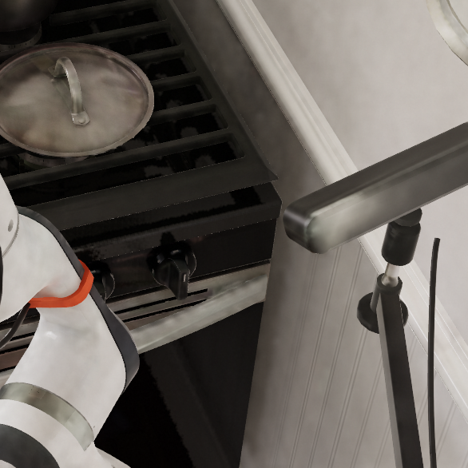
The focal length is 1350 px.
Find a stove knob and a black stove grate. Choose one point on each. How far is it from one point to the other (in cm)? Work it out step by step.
Stove knob: pixel (174, 263), depth ≈ 147.6 cm
Black stove grate: pixel (252, 167), depth ≈ 146.8 cm
Difference across the image ≈ 13.6 cm
Depth difference = 147.6 − 146.8 = 0.8 cm
Distance = √(difference across the image² + depth difference²) = √(13.6² + 0.8²) = 13.6 cm
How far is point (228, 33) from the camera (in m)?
1.792
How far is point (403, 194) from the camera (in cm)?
89.2
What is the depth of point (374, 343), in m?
1.517
